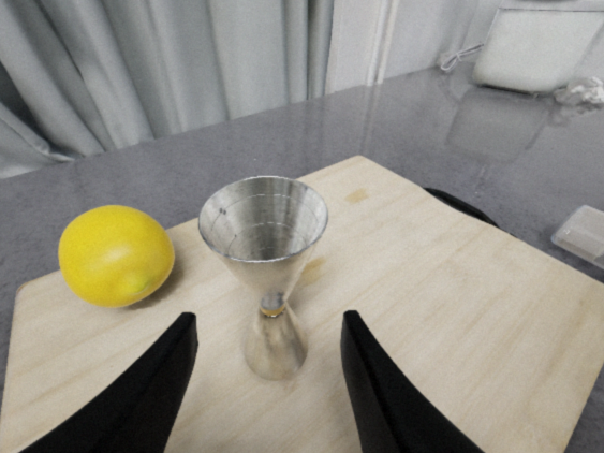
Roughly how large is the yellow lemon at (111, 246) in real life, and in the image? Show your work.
Actual span ~ 7.0 cm
Opposite edges: (92, 209), (138, 300)
Span in the image = sqrt((138 - 92)**2 + (300 - 209)**2) = 102 px
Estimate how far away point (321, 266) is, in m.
0.215
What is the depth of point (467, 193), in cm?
32.7
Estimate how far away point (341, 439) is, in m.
0.132
